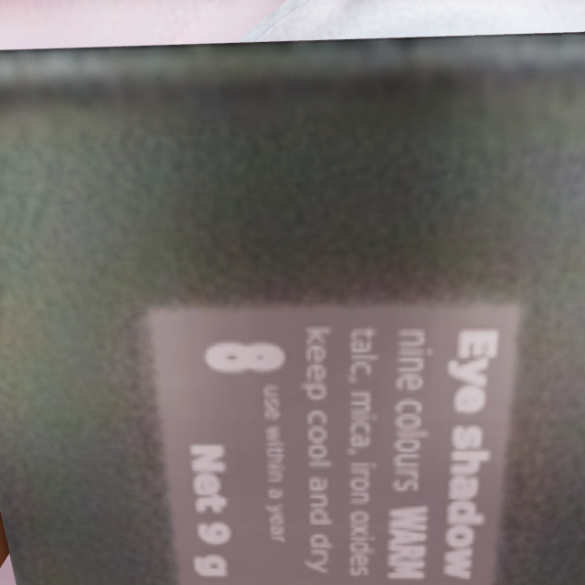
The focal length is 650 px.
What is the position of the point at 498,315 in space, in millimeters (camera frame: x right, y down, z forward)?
(16, 2, 50)

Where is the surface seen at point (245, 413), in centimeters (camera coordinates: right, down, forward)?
(-0.4, 1.0, 5.4)

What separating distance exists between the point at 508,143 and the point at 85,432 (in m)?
0.04

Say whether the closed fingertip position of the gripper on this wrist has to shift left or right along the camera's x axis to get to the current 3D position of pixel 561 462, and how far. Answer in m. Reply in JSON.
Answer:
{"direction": "right", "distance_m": 0.017}

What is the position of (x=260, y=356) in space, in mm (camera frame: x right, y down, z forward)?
(-3, 5, 52)

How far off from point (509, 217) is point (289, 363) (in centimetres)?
2.0

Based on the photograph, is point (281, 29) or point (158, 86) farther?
point (281, 29)

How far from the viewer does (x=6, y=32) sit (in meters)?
0.09

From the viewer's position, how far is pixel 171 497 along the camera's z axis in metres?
0.06

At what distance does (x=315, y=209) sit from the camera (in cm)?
4.8

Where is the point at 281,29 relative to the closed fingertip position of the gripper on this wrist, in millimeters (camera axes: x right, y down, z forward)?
(-7, -46, 12)

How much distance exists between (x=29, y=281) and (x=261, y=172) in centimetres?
2.0

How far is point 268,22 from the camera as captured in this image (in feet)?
0.26

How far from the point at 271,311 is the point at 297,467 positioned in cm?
1.5

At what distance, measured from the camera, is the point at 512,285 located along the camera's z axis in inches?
1.94

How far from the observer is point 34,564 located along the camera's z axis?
6.1 centimetres

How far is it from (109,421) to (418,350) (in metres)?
0.03

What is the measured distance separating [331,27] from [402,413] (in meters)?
0.05

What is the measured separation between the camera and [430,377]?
0.05m

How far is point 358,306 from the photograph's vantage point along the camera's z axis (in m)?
0.05

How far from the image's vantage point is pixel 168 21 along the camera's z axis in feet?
0.30

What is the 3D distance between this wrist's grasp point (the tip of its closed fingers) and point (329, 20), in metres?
0.05
